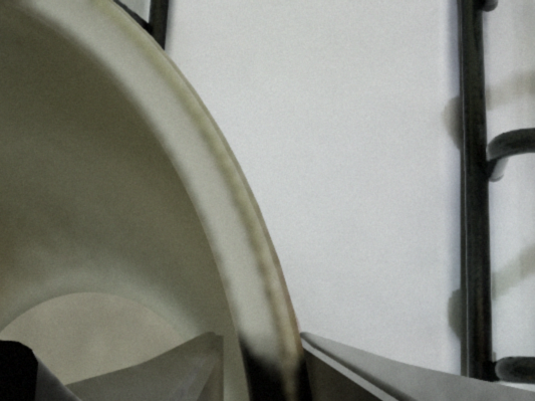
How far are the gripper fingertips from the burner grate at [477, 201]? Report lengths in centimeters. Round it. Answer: around 14cm
